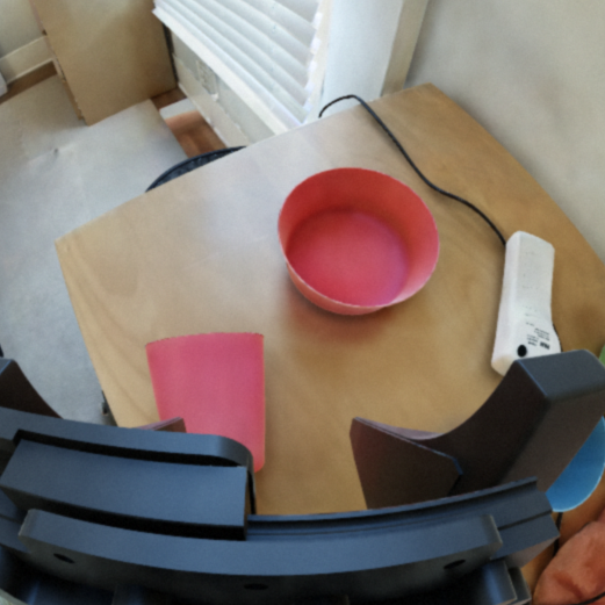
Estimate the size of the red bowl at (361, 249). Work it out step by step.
Physical span: about 12.1 cm
Edges: (285, 262), (430, 212)
Span in pixels = sqrt((430 - 285)^2 + (262 - 212)^2) = 153 px
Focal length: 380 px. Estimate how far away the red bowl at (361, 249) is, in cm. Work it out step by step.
Depth = focal length * physical span / span in pixels = 380 * 12.1 / 153 = 30.1 cm
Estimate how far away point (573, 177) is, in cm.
32.1
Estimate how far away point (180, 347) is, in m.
0.197
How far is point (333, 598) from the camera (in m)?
0.028
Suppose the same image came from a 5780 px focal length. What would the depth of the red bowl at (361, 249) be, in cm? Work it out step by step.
Depth = focal length * physical span / span in pixels = 5780 * 12.1 / 153 = 457.1 cm
